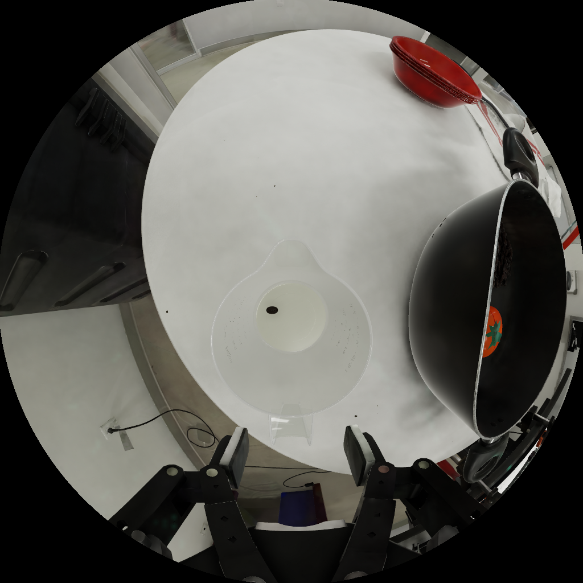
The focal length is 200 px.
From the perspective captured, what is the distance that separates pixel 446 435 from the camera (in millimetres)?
191

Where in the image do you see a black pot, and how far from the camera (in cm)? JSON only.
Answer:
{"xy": [453, 323], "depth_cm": 10.1}

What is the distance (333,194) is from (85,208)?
334 mm

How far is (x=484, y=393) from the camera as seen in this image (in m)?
0.15

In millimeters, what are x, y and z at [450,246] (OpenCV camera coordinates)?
(118, -33, 116)

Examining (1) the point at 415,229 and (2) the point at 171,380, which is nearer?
(1) the point at 415,229

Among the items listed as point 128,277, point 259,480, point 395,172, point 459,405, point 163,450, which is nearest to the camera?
point 459,405

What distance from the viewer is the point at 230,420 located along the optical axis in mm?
944

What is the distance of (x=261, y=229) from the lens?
17.6 centimetres

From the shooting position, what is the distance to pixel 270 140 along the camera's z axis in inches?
6.71

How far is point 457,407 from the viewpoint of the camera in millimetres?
99

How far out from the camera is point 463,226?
106 mm

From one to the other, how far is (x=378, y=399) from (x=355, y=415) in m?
0.03

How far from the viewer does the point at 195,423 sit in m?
0.95

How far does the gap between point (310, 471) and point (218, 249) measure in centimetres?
148.5

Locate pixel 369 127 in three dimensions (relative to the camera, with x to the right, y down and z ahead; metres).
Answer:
(0.091, -0.191, 0.170)

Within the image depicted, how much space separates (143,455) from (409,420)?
3.817 ft

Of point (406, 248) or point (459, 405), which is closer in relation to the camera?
point (459, 405)

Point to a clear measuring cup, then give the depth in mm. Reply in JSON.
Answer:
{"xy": [317, 320], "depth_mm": 178}
